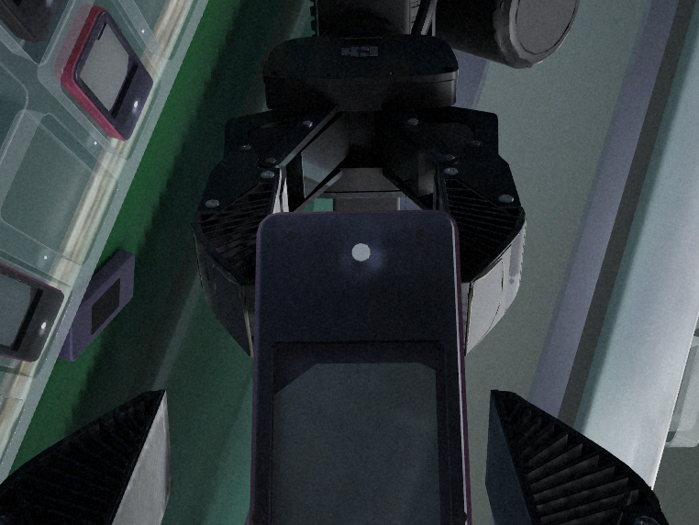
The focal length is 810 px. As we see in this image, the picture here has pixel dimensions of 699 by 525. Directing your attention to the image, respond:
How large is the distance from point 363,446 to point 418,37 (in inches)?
7.83

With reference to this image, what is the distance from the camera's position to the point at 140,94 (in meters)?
0.60

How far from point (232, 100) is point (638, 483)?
0.83 meters

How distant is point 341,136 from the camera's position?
0.32m

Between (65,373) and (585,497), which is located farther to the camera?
(65,373)

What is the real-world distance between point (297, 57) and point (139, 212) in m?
0.48

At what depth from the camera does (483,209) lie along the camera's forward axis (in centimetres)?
25.0

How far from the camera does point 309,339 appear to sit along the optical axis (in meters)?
0.21

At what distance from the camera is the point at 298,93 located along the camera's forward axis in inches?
12.24

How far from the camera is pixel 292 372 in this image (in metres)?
0.21

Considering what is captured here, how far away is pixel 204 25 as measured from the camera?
77.8cm

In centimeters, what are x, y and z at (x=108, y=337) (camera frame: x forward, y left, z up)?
(79.5, 23.6, -7.3)

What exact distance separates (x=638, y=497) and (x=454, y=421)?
0.183ft

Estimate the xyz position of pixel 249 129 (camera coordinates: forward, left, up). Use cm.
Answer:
(31.4, 3.9, 5.1)

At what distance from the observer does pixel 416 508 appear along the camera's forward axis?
19.8cm

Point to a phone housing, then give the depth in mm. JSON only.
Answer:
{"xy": [339, 371], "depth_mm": 208}

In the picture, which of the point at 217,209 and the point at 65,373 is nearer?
the point at 217,209

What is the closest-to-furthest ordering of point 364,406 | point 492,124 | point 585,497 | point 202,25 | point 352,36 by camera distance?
1. point 585,497
2. point 364,406
3. point 492,124
4. point 352,36
5. point 202,25
